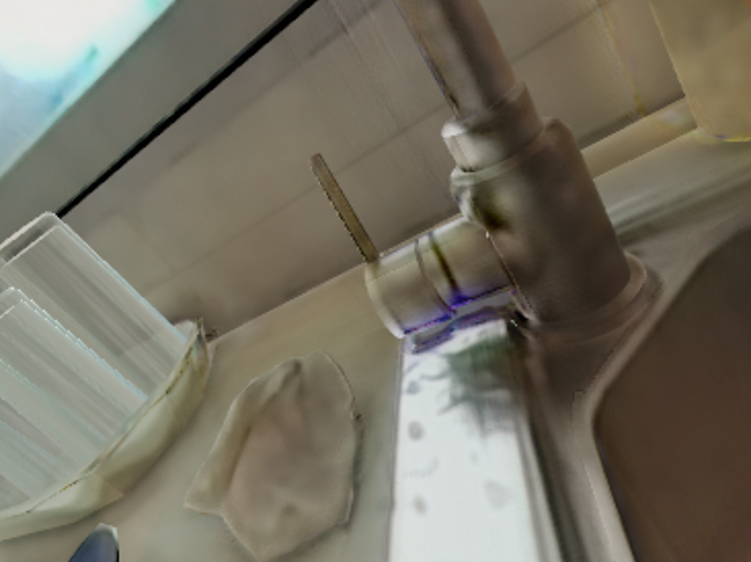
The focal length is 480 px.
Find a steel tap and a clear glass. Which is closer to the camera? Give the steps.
Steel tap: at (557, 296), depth ≈ 18.3 cm
Clear glass: at (37, 374), depth ≈ 29.4 cm
Comparison: 18.3 < 29.4
Closer to the camera: steel tap
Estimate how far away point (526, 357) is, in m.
0.198
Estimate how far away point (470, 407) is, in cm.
18.7
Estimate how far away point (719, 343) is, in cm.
20.5
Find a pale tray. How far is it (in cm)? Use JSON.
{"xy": [138, 450], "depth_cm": 30.8}
